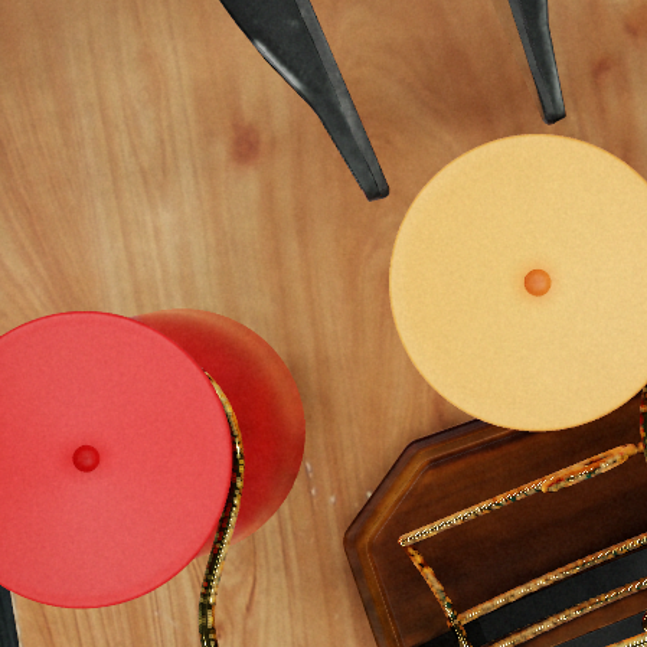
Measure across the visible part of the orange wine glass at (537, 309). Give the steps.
True size ≈ 7.5 cm
Endpoints: (537, 134), (537, 430)
Apparent size = 430 - 134 = 296 px
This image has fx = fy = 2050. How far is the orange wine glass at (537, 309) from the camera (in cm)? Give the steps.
Depth = focal length × true size / apparent size = 2050 × 7.5 / 296 = 51.9 cm
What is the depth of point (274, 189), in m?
0.792
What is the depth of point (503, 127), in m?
0.799
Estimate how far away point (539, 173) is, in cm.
52.5
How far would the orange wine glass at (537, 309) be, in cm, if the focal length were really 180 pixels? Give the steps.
Depth = focal length × true size / apparent size = 180 × 7.5 / 296 = 4.6 cm
